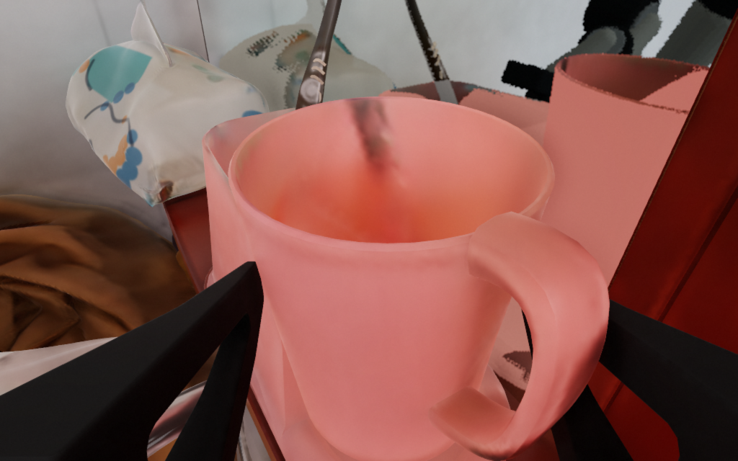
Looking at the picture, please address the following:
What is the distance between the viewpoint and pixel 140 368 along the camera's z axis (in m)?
0.065

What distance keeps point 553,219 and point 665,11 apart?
70 millimetres

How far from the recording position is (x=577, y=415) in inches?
3.93

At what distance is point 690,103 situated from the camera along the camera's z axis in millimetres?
109

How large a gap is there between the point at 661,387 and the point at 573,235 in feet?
0.292

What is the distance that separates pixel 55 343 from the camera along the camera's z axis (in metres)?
0.391

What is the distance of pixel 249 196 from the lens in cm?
11.9

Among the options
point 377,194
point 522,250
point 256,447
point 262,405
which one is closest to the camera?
point 522,250

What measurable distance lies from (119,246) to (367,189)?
460 mm

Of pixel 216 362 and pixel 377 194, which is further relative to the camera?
pixel 377 194

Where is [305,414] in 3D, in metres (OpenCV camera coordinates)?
(-0.026, 0.075, 0.179)

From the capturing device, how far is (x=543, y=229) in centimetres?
8.0

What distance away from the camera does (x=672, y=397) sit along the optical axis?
0.066 m

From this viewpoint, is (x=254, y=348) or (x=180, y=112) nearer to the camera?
(x=254, y=348)

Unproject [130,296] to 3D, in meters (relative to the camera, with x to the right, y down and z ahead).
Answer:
(-0.235, 0.065, 0.431)

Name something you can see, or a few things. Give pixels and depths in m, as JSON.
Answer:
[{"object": "dark toothbrush", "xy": [316, 83], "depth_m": 0.204}, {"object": "pink mug", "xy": [414, 323], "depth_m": 0.098}, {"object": "white tissue pack", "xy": [129, 127], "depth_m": 0.315}]

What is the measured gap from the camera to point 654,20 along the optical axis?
0.363 feet

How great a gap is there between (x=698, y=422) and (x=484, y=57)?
13.5 cm
